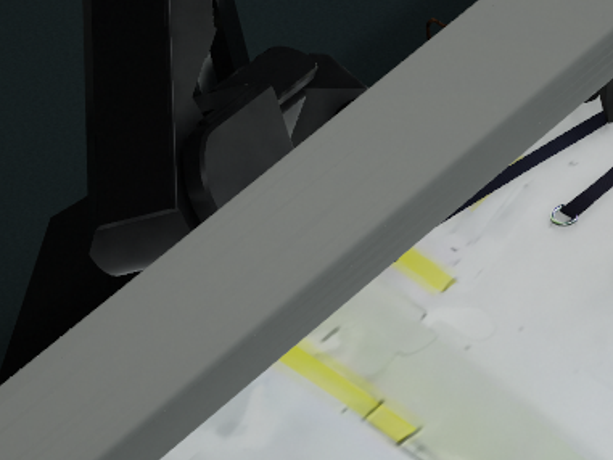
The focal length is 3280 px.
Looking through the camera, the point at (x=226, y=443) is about 2.70 m away.
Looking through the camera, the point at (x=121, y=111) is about 2.39 m away.
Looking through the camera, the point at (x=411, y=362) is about 2.73 m away.
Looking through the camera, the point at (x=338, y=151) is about 1.53 m away.
